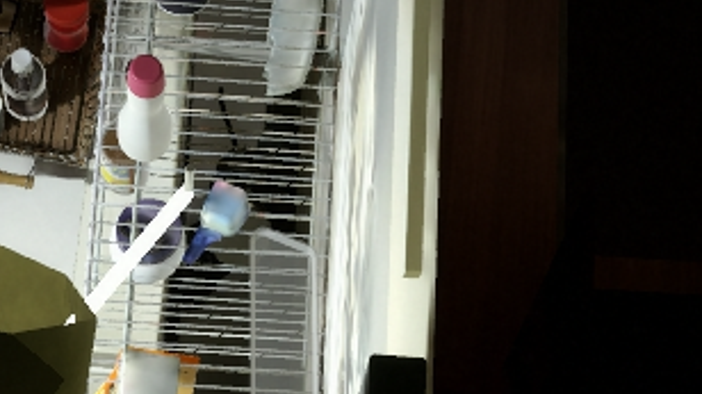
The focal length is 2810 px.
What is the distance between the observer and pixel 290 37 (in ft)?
13.034

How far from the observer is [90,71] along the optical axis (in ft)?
14.027

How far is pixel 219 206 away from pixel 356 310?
0.238 meters

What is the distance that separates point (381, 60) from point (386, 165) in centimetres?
20.9

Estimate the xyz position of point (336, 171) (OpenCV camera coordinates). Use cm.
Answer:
(-2.1, -3.5, 396.4)

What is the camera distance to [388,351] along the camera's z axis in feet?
9.353

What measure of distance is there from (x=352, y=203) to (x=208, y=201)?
0.199 metres

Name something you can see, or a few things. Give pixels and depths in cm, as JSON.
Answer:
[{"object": "box", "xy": [149, 386], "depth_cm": 338.6}, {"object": "white bottle", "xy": [144, 78], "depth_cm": 331.4}, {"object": "translucent grey tray", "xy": [279, 304], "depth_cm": 346.5}]

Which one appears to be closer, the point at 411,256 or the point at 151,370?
the point at 411,256

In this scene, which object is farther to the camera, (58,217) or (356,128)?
(58,217)

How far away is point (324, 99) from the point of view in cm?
437.2

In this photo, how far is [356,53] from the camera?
3672 mm

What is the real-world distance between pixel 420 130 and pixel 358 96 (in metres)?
0.999

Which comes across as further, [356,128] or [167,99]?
[167,99]

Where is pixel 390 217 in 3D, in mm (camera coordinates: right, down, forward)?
(42, 21, 2937)

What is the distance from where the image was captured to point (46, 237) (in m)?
4.196

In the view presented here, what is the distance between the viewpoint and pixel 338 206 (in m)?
3.849

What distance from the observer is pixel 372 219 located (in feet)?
10.500
